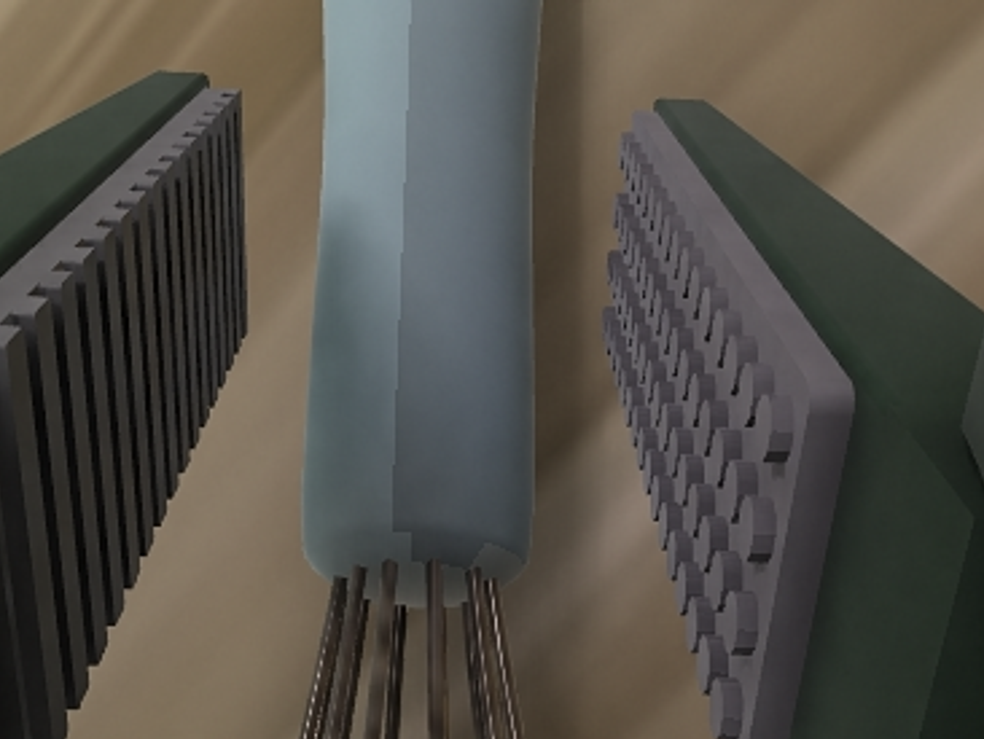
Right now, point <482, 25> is 28 millimeters from the gripper tips.
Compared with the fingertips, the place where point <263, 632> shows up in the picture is lower.
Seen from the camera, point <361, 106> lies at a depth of 130 millimeters.
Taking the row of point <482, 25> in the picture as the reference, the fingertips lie below it.
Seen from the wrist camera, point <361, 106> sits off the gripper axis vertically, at 8 millimeters up.
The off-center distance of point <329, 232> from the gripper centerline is 10 millimeters to the left.
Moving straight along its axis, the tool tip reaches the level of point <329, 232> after 10 millimeters.
